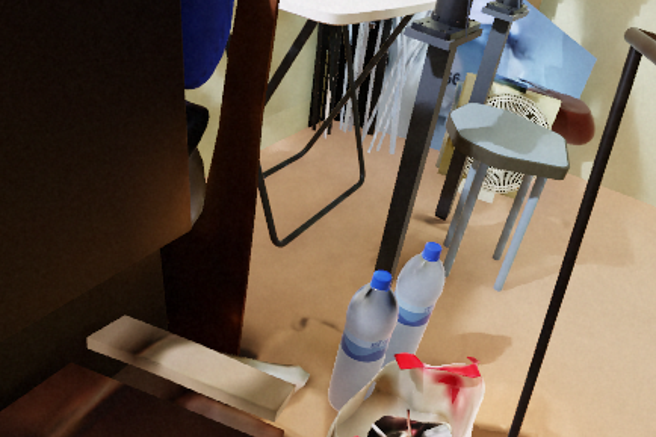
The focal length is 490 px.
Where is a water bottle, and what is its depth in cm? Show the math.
Pixel: (368, 312)
Endpoints: (341, 334), (386, 349)
Apparent span = sqrt((386 - 341)^2 + (349 - 334)^2) = 47 px
Actual span ≈ 8.0 cm
Distance = focal length * actual span / apparent span = 490 * 8.0 / 47 = 83.4 cm
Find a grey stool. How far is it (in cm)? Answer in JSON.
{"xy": [516, 147], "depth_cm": 112.2}
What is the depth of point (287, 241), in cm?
130.7
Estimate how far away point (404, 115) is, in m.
2.020
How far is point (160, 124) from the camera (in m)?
0.599
